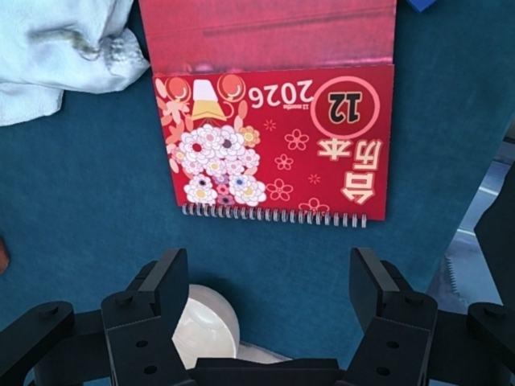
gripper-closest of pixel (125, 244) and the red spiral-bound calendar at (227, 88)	red spiral-bound calendar
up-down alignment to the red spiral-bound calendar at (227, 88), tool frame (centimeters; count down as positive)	-7.3
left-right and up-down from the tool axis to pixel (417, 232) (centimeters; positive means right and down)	[13.8, 5.6]
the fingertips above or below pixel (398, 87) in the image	below
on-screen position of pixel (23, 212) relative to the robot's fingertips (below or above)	above
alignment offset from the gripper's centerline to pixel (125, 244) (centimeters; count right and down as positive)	[-17.8, 11.3]
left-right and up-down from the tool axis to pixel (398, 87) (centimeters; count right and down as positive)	[10.7, -7.4]
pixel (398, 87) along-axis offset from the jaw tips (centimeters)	20.0
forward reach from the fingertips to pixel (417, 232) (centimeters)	20.8
